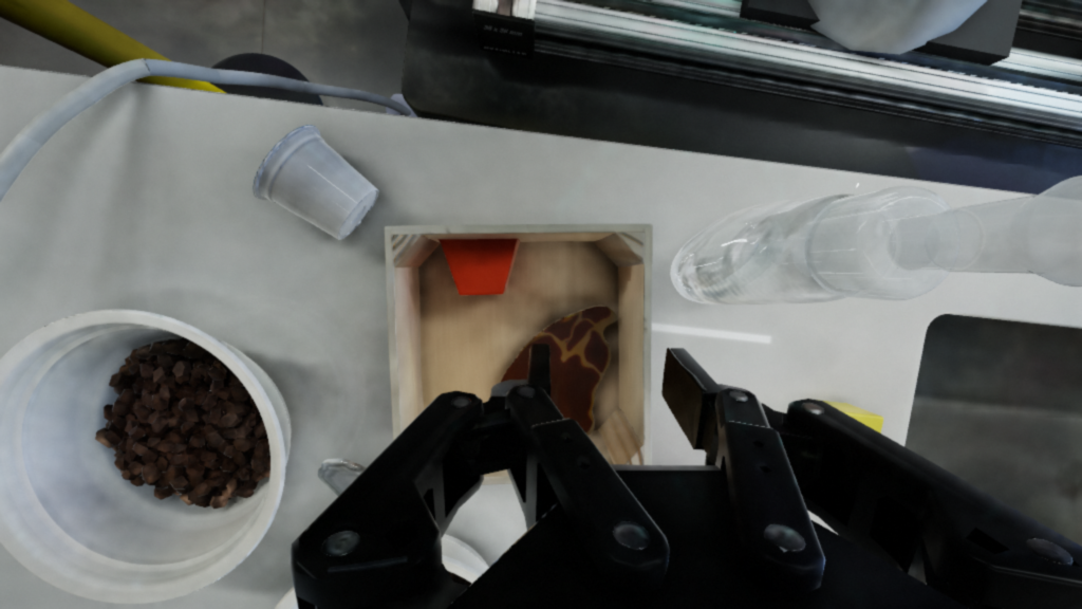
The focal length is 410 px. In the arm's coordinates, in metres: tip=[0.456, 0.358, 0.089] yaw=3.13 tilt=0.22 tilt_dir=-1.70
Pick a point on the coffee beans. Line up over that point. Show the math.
Coffee beans: pixel (132, 386)
Going straight down, the gripper lands at: (578, 332)
Offset right in the picture ≈ -0.268 m
Offset up in the picture ≈ -0.038 m
Picture right, in the arm's axes = (cos(yaw), sin(yaw)) = (cos(3.13), sin(3.13)) = (-1.000, 0.012)
Picture up, in the arm's axes = (-sin(yaw), cos(yaw)) = (-0.012, -1.000)
Move = offset right * picture right + offset up * picture up = -0.268 * (-1.000, 0.012) + (-0.038) * (-0.012, -1.000) = (0.268, 0.035) m
New position = tip + move = (0.456, 0.358) + (0.268, 0.035) = (0.724, 0.393) m
Distance to move = sqrt(0.268^2 + 0.035^2) = 0.270 m
Lined up already (within 0.02 m)? 0.270 >= 0.02, so no
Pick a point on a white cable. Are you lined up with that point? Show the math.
White cable: pixel (61, 114)
Going straight down, the gripper lands at: (578, 332)
Offset right in the picture ≈ -0.283 m
Offset up in the picture ≈ 0.114 m
Picture right, in the arm's axes = (cos(yaw), sin(yaw)) = (cos(3.13), sin(3.13)) = (-1.000, 0.012)
Picture up, in the arm's axes = (-sin(yaw), cos(yaw)) = (-0.012, -1.000)
Move = offset right * picture right + offset up * picture up = -0.283 * (-1.000, 0.012) + 0.114 * (-0.012, -1.000) = (0.282, -0.117) m
New position = tip + move = (0.456, 0.358) + (0.282, -0.117) = (0.738, 0.241) m
Distance to move = sqrt(0.282^2 + (-0.117)^2) = 0.305 m
Lined up (within 0.02 m)? 0.305 >= 0.02, so no
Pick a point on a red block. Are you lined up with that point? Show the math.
Red block: pixel (493, 258)
Going straight down, the gripper lands at: (578, 332)
Offset right in the picture ≈ -0.051 m
Offset up in the picture ≈ 0.044 m
Picture right, in the arm's axes = (cos(yaw), sin(yaw)) = (cos(3.13), sin(3.13)) = (-1.000, 0.012)
Picture up, in the arm's axes = (-sin(yaw), cos(yaw)) = (-0.012, -1.000)
Move = offset right * picture right + offset up * picture up = -0.051 * (-1.000, 0.012) + 0.044 * (-0.012, -1.000) = (0.050, -0.045) m
New position = tip + move = (0.456, 0.358) + (0.050, -0.045) = (0.506, 0.313) m
Distance to move = sqrt(0.050^2 + (-0.045)^2) = 0.067 m
Lined up (within 0.02 m)? 0.067 >= 0.02, so no
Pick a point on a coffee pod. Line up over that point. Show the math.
Coffee pod: pixel (325, 195)
Going straight down, the gripper lands at: (578, 332)
Offset right in the picture ≈ -0.140 m
Offset up in the picture ≈ 0.074 m
Picture right, in the arm's axes = (cos(yaw), sin(yaw)) = (cos(3.13), sin(3.13)) = (-1.000, 0.012)
Picture up, in the arm's axes = (-sin(yaw), cos(yaw)) = (-0.012, -1.000)
Move = offset right * picture right + offset up * picture up = -0.140 * (-1.000, 0.012) + 0.074 * (-0.012, -1.000) = (0.139, -0.076) m
New position = tip + move = (0.456, 0.358) + (0.139, -0.076) = (0.595, 0.282) m
Distance to move = sqrt(0.139^2 + (-0.076)^2) = 0.158 m
Lined up already (within 0.02 m)? 0.158 >= 0.02, so no
